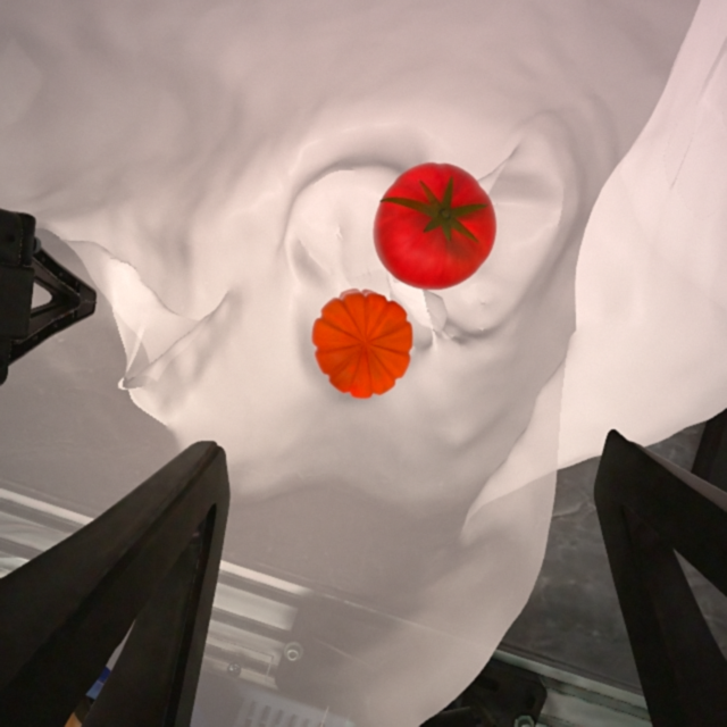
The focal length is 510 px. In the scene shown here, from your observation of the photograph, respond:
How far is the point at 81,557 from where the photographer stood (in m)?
0.060

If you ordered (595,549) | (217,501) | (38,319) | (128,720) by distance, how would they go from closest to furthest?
(128,720)
(217,501)
(38,319)
(595,549)

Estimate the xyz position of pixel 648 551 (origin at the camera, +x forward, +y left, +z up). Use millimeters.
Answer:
(89, -50, -33)

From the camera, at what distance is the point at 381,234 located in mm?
311

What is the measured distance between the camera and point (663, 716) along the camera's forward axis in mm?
79

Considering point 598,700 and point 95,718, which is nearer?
point 95,718

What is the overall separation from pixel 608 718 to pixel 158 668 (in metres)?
0.458

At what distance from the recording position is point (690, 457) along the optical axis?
0.385m

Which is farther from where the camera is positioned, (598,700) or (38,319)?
(598,700)

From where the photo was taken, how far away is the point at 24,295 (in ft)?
0.623

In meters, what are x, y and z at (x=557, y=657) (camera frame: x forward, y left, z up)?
(0.397, -0.151, -0.229)

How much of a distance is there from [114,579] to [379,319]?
0.879ft

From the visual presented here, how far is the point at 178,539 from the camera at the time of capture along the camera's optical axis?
76mm

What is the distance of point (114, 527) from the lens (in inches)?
2.63

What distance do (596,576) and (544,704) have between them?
0.112m

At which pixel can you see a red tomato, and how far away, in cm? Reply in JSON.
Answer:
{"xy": [444, 201], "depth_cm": 30.1}

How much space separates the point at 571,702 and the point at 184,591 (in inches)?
17.12

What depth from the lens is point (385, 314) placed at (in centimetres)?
31.7

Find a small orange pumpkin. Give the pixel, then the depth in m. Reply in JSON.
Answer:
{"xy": [360, 334], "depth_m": 0.315}
